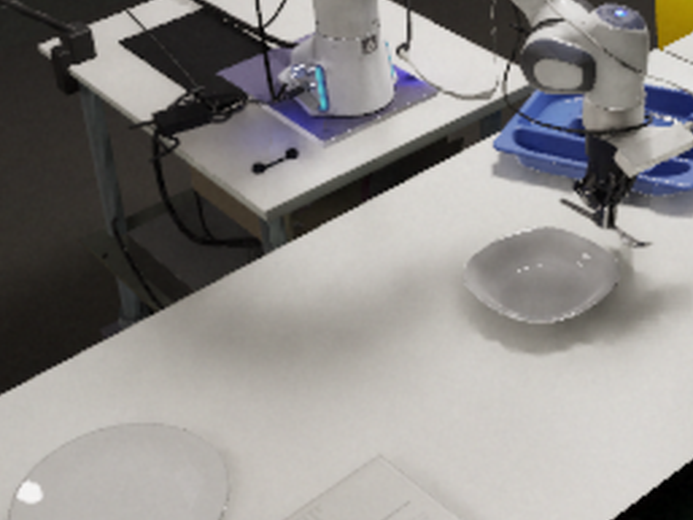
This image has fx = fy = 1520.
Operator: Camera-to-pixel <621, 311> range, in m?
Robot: 2.18 m
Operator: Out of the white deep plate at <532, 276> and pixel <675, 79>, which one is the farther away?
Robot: pixel <675, 79>
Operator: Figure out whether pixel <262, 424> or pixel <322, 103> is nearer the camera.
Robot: pixel <262, 424>
